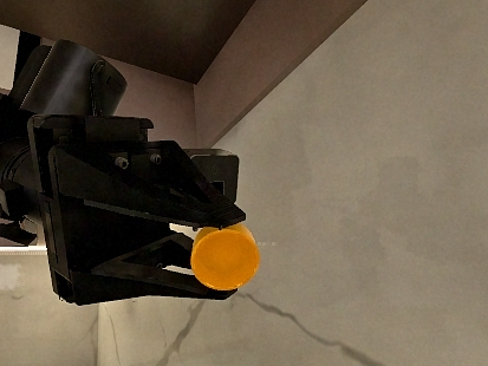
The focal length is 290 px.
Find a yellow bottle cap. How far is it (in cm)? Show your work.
Position in the image: (225, 265)
Edges: (191, 261), (259, 254)
Apparent size = sqrt((259 - 191)^2 + (261 - 254)^2) = 68 px
Real size ≈ 2.9 cm
Distance from the camera = focal length * real size / apparent size = 290 * 2.9 / 68 = 12.4 cm
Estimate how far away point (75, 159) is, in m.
0.12
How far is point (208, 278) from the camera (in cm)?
12.7
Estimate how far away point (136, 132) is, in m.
0.16
